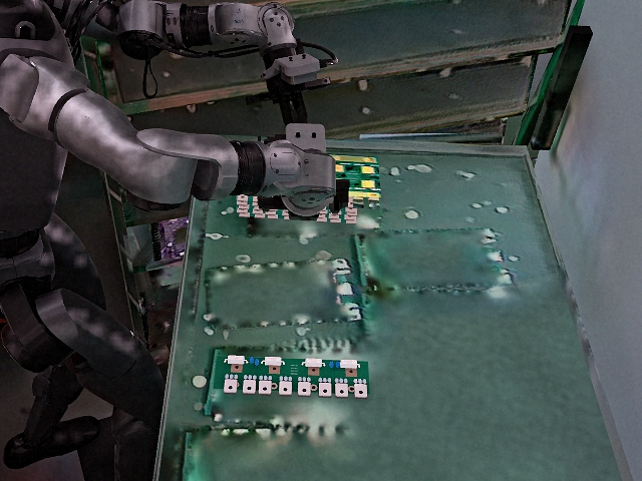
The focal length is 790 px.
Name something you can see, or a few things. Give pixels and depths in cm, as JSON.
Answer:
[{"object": "green circuit board", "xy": [242, 367], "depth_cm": 93.8}]

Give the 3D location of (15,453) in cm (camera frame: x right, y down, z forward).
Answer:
(-63.5, 44.3, 162.6)

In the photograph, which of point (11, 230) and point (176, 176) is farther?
point (11, 230)

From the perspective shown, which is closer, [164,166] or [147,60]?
[164,166]

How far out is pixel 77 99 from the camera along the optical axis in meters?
0.790

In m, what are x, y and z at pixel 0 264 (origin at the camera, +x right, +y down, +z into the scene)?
(-0.450, 0.033, 1.096)

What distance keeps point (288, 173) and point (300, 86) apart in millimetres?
334

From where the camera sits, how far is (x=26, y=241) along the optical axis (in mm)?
1117

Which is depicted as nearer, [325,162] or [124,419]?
[325,162]

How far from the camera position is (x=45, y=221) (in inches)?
41.69

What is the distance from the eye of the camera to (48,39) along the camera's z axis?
0.898 m

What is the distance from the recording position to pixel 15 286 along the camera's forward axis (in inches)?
44.03

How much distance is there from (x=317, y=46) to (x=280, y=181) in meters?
0.399

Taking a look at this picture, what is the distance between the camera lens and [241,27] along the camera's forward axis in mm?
1113

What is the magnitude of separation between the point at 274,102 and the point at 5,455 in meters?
0.995

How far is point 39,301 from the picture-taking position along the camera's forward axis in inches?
43.89

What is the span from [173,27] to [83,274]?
0.488 metres

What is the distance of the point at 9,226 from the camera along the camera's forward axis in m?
1.037
